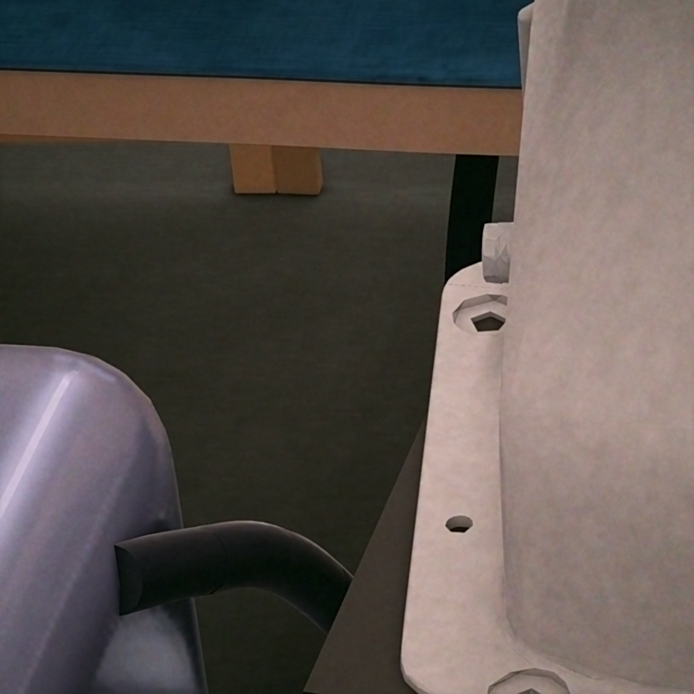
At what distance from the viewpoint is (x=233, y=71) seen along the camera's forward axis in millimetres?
779

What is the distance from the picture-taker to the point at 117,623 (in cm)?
58.8

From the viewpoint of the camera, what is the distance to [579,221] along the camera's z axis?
526 mm

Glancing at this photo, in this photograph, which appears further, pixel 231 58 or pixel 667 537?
pixel 231 58

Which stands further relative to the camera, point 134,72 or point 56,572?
point 134,72

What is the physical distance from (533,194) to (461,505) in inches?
2.93

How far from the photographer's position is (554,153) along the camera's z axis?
54.2 cm

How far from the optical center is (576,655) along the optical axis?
52.7 centimetres

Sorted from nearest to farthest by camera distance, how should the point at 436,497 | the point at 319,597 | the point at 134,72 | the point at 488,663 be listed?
the point at 488,663
the point at 436,497
the point at 319,597
the point at 134,72

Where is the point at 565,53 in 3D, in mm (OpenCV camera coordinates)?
(45, -61, 553)

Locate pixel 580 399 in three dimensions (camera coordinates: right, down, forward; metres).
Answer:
(0.045, 0.010, 0.510)

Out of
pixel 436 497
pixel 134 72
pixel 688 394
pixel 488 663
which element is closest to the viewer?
pixel 688 394

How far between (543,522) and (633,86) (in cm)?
8.9

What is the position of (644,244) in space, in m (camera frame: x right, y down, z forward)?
(0.058, -0.020, 0.515)

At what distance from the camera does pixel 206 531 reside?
615 millimetres

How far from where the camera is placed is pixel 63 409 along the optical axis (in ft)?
1.971

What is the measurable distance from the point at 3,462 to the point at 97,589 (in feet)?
0.115

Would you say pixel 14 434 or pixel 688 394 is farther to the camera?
pixel 14 434

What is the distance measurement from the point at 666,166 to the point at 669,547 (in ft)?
0.244

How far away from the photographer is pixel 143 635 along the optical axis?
0.607m

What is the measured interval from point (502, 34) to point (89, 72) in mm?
123

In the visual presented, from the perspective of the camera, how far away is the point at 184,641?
641 millimetres

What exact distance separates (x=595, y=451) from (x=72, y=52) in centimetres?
33.5
